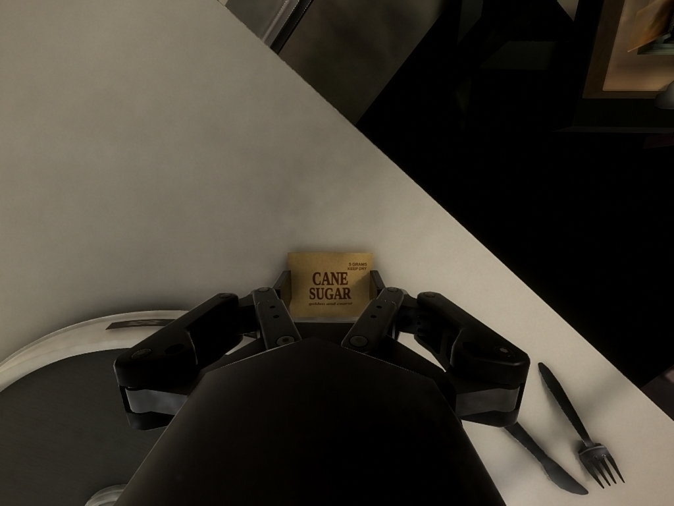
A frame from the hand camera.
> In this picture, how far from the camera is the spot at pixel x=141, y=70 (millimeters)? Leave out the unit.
148
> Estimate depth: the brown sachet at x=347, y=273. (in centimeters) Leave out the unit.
17.5
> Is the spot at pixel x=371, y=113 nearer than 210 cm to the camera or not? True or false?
True
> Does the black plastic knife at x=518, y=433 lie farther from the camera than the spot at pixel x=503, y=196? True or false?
False
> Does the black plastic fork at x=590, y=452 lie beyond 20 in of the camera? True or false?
False
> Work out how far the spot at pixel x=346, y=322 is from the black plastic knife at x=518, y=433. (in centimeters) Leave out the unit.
22.0
